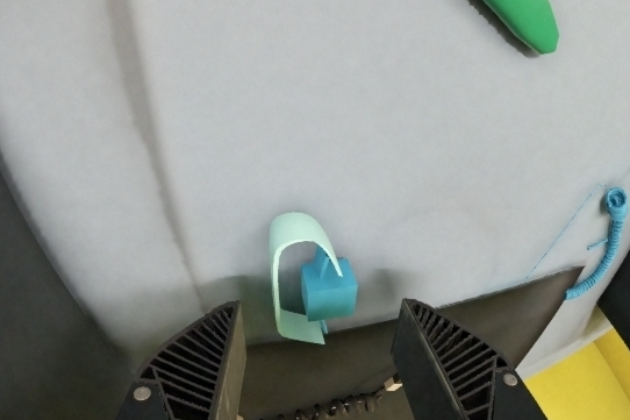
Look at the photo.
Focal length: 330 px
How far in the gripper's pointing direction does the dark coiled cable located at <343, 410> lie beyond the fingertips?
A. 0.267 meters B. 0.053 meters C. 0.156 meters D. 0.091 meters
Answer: B.
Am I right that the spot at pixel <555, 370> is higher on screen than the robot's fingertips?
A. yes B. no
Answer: B.
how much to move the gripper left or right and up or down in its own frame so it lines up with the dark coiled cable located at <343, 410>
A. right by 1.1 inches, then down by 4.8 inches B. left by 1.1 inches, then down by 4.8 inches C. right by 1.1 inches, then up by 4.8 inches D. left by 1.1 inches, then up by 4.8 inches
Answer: A.
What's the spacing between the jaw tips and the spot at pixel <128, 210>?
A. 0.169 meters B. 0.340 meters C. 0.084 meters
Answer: C.
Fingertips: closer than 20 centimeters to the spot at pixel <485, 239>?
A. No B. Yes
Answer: B.
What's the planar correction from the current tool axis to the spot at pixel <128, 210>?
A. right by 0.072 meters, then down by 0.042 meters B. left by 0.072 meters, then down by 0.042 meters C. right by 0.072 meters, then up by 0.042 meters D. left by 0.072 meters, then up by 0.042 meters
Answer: D.
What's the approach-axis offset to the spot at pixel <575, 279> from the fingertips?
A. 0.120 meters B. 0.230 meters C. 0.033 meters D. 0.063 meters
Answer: D.
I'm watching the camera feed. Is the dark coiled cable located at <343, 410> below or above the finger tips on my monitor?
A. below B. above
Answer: A.
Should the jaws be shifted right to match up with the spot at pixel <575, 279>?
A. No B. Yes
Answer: B.
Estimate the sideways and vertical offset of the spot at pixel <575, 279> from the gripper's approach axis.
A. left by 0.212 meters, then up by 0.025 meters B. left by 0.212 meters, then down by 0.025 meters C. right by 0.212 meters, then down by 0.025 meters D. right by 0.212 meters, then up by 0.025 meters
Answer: C.
